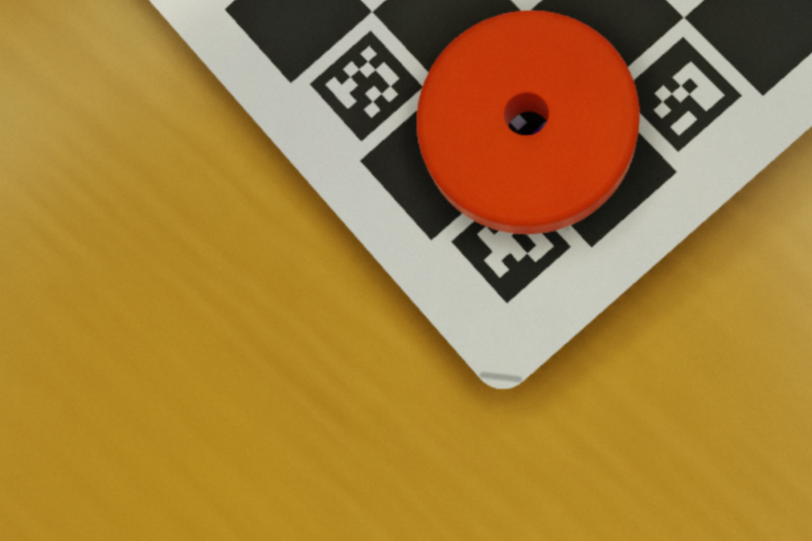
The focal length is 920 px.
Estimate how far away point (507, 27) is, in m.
0.157
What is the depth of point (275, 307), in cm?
17.1
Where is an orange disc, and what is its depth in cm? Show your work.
Pixel: (545, 163)
Edges: (416, 122), (640, 122)
Apparent size = 640 - 416 = 224 px
Physical size ≈ 3.8 cm
Distance = focal length × physical size / apparent size = 920 × 3.8 / 224 = 15.6 cm
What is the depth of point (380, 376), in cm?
16.8
